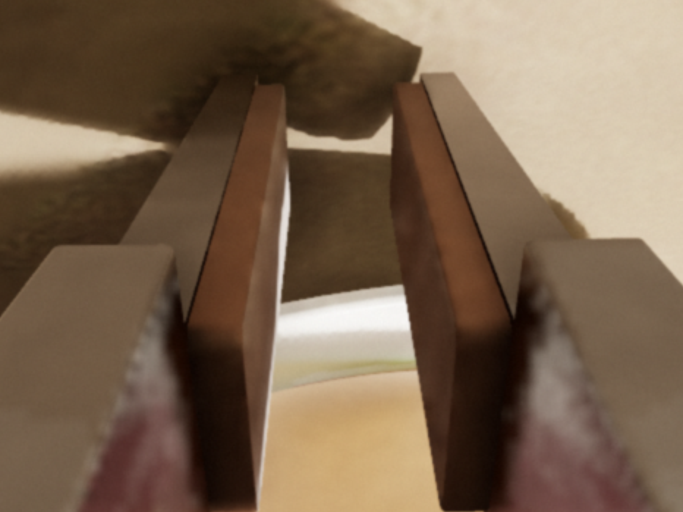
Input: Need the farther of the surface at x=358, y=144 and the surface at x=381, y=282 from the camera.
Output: The surface at x=381, y=282.
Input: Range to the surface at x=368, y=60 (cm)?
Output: 8.4 centimetres.
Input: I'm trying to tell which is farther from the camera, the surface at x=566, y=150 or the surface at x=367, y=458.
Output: The surface at x=566, y=150.
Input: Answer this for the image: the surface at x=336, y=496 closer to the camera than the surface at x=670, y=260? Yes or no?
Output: Yes.
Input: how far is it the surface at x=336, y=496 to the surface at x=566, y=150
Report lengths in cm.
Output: 6.2 centimetres.
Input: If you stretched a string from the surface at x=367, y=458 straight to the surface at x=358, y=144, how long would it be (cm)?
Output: 4.0 centimetres.
